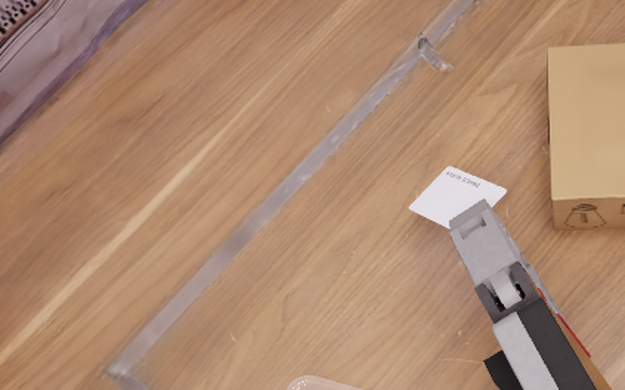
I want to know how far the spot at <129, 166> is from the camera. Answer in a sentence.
The distance between the lens and the spot at <129, 166> is 117.1 cm.
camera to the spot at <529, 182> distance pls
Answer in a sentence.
As far as I can tell, the spot at <529, 182> is 108.9 cm from the camera.
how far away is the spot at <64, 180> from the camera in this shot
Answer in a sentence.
The spot at <64, 180> has a depth from the camera of 117.8 cm.
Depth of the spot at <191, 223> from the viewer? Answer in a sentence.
In this image, the depth of the spot at <191, 223> is roughly 113.4 cm.
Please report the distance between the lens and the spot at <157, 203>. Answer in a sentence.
From where the picture was taken, the spot at <157, 203> is about 115.0 cm away.
